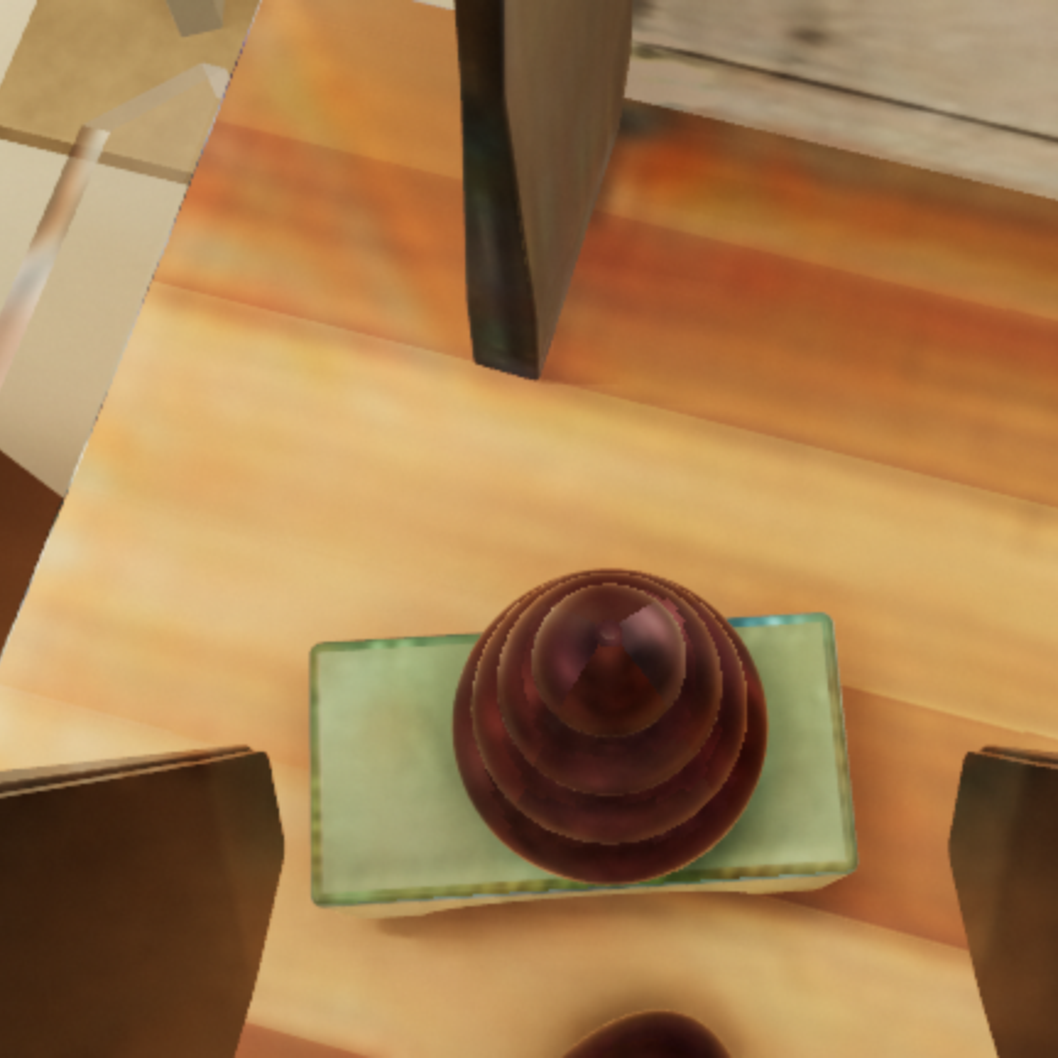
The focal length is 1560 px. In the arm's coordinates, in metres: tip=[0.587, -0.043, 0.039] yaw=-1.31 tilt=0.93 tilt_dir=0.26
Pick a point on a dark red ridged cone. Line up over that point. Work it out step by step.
Dark red ridged cone: at (591, 726)
Going straight down, the gripper lands at: (616, 829)
Error right in the picture ~ -0.002 m
Error up in the picture ~ 0.007 m
Picture right, in the arm's axes = (cos(yaw), sin(yaw)) = (cos(-1.31), sin(-1.31)) = (0.258, -0.966)
Picture up, in the arm's axes = (-sin(yaw), cos(yaw)) = (0.966, 0.258)
Move = error right * picture right + error up * picture up = -0.002 * (0.258, -0.966) + 0.007 * (0.966, 0.258) = (0.006, 0.004) m
Target = tip + move = (0.587, -0.043) + (0.006, 0.004) = (0.593, -0.039) m
Distance to move = sqrt(0.006**2 + 0.004**2) = 0.007 m
Lined up already (within 0.02 m)? 0.007 < 0.02, so yes
